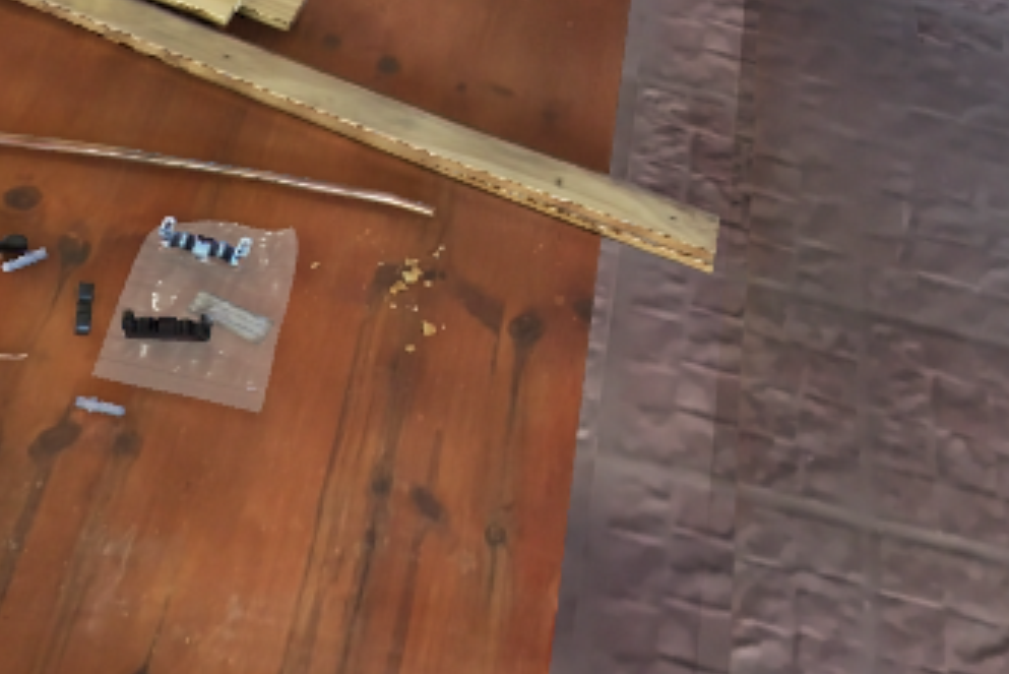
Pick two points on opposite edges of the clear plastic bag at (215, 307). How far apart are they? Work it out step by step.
Physical size ≈ 12.9 cm
Edges: (125, 287), (282, 322)
Size in pixels = √((282 - 125)² + (322 - 287)²) = 161 px
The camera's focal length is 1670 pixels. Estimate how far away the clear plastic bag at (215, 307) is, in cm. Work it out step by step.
Depth = focal length × physical size / size in pixels = 1670 × 12.9 / 161 = 133.8 cm
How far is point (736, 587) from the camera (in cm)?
217.3
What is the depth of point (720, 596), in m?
2.159
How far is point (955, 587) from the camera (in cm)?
223.5
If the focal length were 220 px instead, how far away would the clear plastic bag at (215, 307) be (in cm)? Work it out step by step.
Depth = focal length × physical size / size in pixels = 220 × 12.9 / 161 = 17.6 cm
